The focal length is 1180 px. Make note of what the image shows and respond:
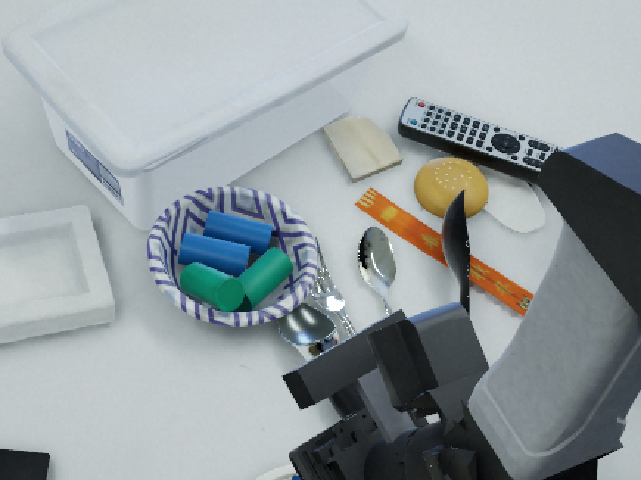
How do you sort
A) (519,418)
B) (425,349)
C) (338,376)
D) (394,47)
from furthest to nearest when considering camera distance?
(394,47)
(338,376)
(425,349)
(519,418)

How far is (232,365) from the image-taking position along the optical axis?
39.48 inches

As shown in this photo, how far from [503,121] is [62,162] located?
449 mm

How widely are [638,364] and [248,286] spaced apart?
51.0 centimetres

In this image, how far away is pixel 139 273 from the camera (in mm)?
1044

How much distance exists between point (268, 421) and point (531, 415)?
420mm

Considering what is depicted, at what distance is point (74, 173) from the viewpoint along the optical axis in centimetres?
110.1

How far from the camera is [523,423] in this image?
1.948ft

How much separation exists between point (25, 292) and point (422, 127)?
0.42m

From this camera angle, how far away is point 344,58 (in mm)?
1068

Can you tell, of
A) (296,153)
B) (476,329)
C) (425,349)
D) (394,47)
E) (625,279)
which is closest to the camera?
(625,279)

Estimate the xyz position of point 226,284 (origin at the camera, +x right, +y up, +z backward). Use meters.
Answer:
(-0.078, -0.037, -0.978)

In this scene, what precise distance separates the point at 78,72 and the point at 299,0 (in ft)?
0.74

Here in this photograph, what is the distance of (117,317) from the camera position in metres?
1.01

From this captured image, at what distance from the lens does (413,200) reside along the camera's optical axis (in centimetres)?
114.2

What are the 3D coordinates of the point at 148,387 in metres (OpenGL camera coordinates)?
(-0.143, -0.123, -0.978)

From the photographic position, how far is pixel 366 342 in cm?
77.9

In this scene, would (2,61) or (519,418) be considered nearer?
(519,418)

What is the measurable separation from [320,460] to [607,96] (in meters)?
0.64

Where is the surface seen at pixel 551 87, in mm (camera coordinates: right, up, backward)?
(243, 161, -1264)

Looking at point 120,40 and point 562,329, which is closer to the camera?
point 562,329

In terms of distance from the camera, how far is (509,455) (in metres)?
0.60

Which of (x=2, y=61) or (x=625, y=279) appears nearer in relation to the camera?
(x=625, y=279)
